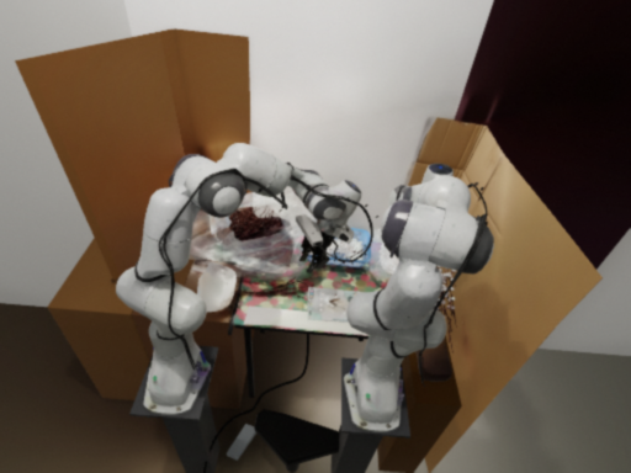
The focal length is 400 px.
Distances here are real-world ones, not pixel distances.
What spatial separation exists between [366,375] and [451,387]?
1.272ft

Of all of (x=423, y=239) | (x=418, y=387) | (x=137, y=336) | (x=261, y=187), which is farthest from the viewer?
(x=137, y=336)

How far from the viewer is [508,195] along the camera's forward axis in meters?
1.21

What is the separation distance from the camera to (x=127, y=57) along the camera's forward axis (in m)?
1.15

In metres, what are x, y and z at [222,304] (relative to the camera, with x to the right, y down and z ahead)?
(-0.341, 0.250, 1.457)

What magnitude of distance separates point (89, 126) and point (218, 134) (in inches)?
16.83

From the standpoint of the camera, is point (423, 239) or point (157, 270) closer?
point (423, 239)

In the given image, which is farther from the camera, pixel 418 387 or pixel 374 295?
pixel 418 387

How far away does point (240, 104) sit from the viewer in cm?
137.1

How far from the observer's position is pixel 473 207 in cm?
139.6

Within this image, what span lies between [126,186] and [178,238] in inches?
22.61

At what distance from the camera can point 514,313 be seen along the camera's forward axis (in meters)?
1.16

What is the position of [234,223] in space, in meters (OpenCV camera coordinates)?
(-0.329, -0.053, 1.620)

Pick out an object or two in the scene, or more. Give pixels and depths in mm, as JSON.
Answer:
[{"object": "flat rectangular glue packaging", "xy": [330, 313], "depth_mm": 1459}, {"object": "long white rectangular strip", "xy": [298, 317], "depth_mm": 1439}]

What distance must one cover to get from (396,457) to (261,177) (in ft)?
4.33

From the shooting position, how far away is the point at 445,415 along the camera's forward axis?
1354 mm

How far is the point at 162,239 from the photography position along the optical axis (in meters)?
0.90

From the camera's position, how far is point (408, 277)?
77.6 centimetres
